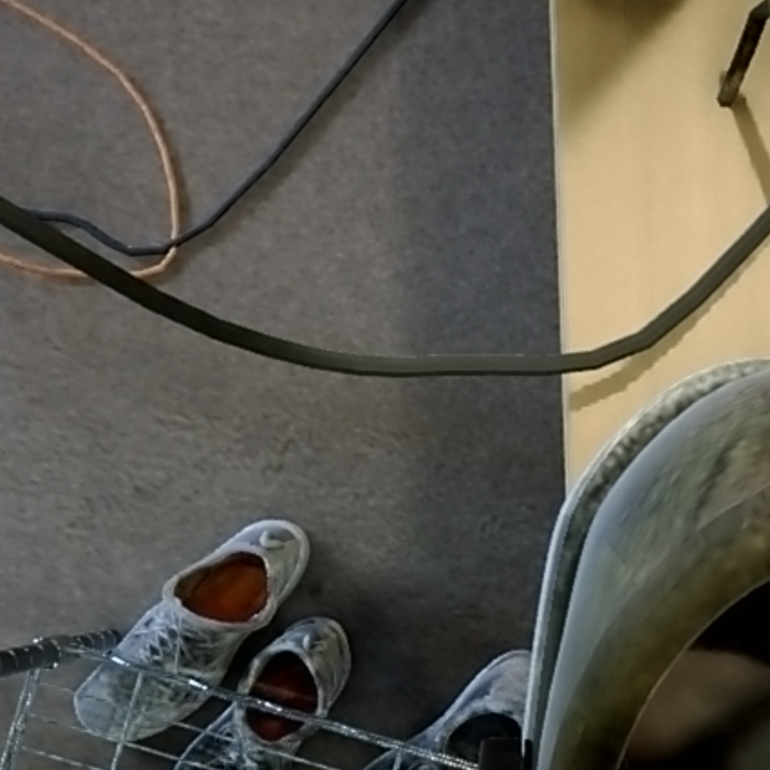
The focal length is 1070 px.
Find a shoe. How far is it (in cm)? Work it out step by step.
Position in the image: (235, 602)
Edge pixels: (181, 571), (253, 630)
Apparent size = √((253 - 181)² + (630 - 571)²) = 93 px
Actual size ≈ 9.3 cm
Distance from the camera = focal length × actual size / apparent size = 1070 × 9.3 / 93 = 107.0 cm
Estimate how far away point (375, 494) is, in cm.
110.0
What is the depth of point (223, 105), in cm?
110.9
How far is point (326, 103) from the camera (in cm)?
110.9
